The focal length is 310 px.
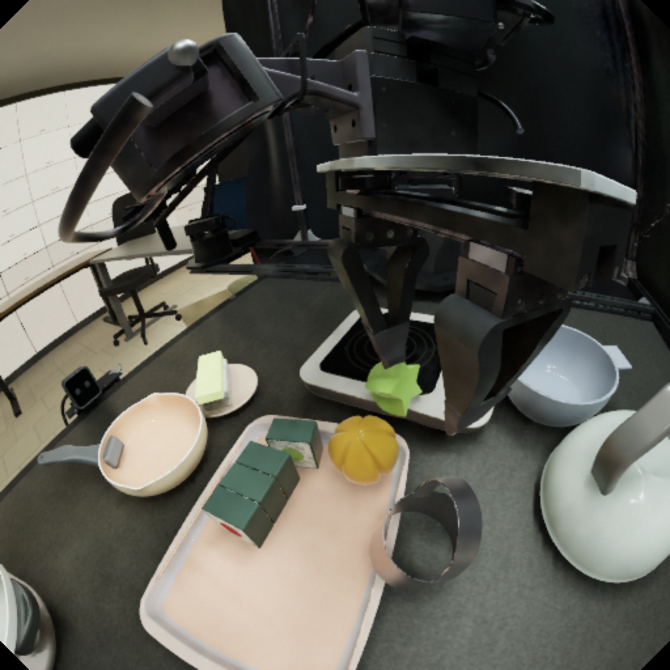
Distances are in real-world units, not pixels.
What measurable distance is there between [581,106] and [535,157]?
15.1 cm

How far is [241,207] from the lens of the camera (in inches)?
49.81

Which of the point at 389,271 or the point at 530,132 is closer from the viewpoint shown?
the point at 389,271

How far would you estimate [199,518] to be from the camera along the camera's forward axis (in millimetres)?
196

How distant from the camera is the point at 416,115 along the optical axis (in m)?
0.08

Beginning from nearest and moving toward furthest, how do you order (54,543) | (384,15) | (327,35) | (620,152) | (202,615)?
(384,15), (202,615), (54,543), (620,152), (327,35)

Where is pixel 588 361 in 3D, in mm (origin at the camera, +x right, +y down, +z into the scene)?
(260, 28, 246)

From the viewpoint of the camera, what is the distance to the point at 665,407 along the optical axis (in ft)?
0.30

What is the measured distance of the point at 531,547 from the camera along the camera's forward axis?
14.6 cm

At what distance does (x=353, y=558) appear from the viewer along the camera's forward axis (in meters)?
0.17

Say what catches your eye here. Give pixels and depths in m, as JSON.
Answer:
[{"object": "peach frying pan", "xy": [172, 445], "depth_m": 0.267}, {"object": "green sushi slice", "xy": [285, 478], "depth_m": 0.204}]

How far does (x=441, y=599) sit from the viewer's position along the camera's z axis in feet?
0.44

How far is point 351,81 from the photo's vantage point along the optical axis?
0.239 feet

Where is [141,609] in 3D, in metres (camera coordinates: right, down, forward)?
(-0.129, 0.184, 0.122)

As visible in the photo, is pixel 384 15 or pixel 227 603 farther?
pixel 227 603

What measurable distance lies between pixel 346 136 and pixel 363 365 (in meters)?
0.22

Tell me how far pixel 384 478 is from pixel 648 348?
1.319 feet

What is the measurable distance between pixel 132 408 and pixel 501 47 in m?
0.82
